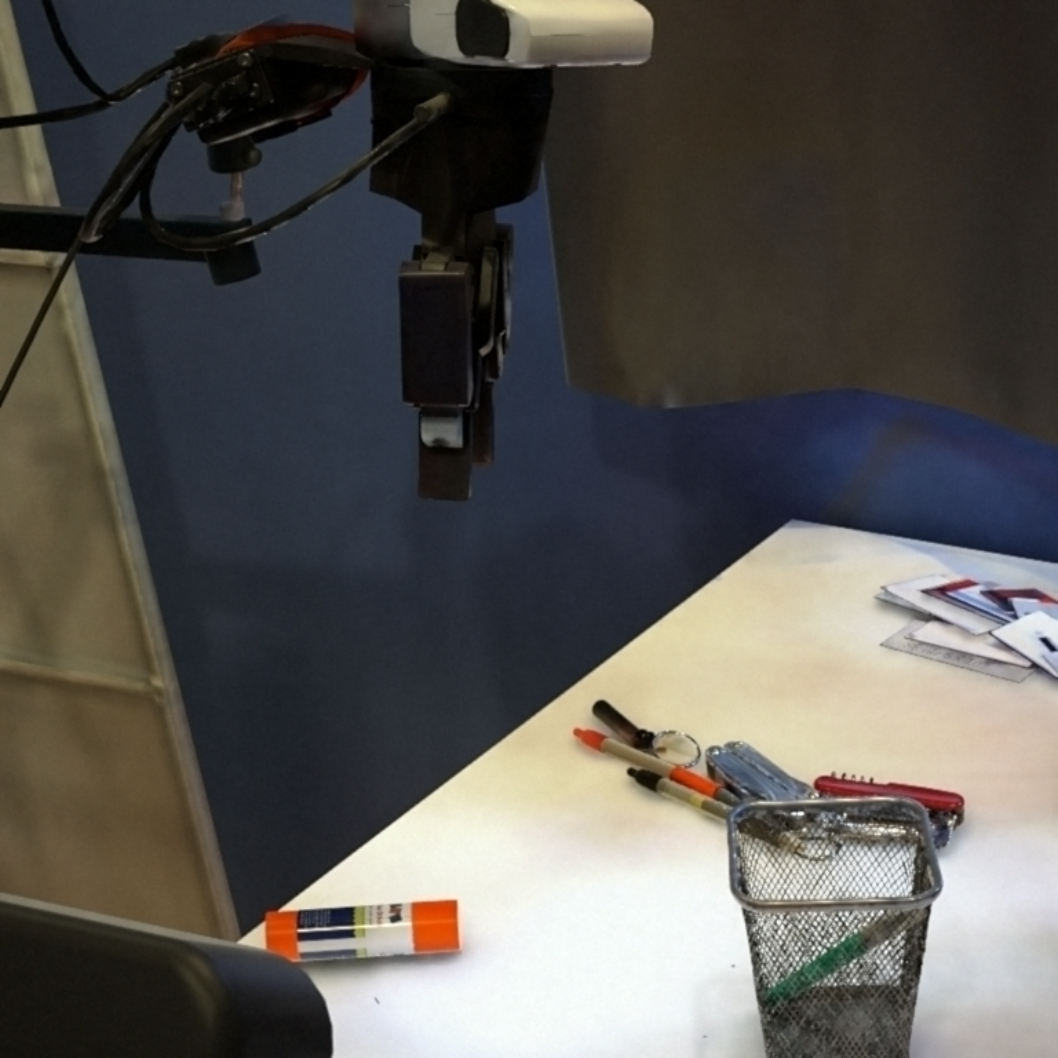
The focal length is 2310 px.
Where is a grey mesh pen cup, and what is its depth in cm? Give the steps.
Location: (813, 1036)
Edge pixels: (746, 932), (929, 921)
Apparent size = sqrt((929 - 746)^2 + (932 - 921)^2) = 183 px
Actual size ≈ 8.5 cm
Depth = focal length * actual size / apparent size = 2310 * 8.5 / 183 = 107.3 cm
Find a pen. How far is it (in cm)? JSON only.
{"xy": [717, 810], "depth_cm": 135.3}
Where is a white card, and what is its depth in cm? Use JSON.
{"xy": [1024, 631], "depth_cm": 154.4}
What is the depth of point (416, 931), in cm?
123.1
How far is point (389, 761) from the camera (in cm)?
211.8
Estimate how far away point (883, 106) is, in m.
1.58
